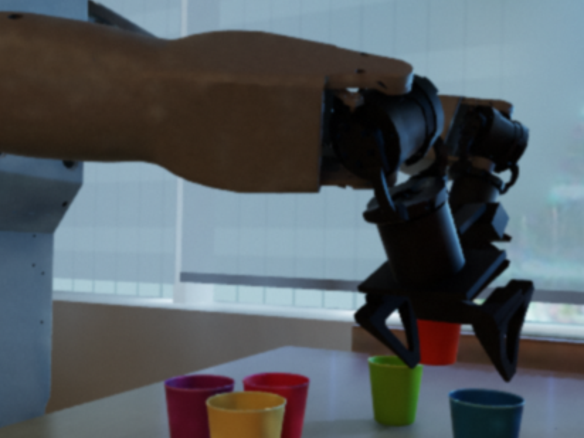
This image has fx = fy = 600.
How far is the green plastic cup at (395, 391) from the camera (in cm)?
78.8
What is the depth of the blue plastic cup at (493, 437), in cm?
57.2
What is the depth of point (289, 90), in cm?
38.6
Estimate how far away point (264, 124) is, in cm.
40.0
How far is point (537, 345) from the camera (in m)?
1.220
